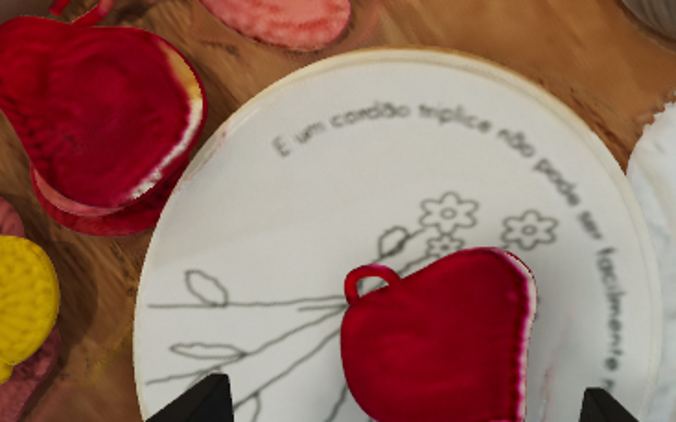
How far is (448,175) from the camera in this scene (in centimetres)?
18.0

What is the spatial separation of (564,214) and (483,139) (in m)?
0.032

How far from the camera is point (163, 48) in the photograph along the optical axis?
0.181 metres

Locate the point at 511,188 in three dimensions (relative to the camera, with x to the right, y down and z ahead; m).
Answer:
(0.051, -0.006, 0.177)

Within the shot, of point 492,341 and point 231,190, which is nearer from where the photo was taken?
point 492,341

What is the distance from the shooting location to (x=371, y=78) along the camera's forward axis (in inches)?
7.23

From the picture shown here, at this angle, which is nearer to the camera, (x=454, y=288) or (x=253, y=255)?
(x=454, y=288)

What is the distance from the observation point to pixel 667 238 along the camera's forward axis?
18.0 centimetres

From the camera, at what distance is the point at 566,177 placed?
0.174 m

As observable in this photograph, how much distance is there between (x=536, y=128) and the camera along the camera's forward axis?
175mm

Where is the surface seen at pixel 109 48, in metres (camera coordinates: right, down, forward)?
(-0.063, -0.046, 0.184)

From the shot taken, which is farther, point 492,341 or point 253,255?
point 253,255

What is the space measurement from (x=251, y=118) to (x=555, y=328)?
0.353ft

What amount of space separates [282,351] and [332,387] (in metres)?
0.018

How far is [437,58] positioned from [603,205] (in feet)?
0.213

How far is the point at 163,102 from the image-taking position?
0.182 m

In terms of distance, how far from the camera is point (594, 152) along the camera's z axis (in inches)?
6.79

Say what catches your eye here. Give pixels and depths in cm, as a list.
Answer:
- red crocheted heart (400, 345): 17.6 cm
- small yellow crocheted heart (4, 310): 19.3 cm
